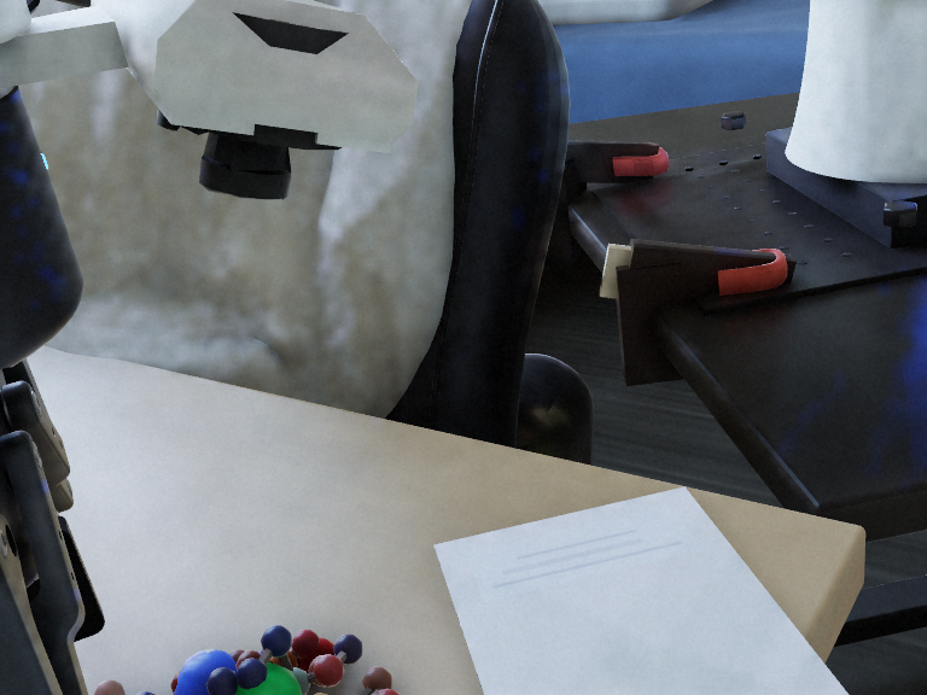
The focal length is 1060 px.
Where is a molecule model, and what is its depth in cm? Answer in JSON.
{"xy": [322, 659], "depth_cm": 29.5}
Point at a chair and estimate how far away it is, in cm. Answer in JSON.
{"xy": [500, 156], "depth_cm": 47.5}
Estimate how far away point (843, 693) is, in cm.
27.8
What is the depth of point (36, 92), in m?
0.582
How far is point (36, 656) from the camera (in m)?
0.176
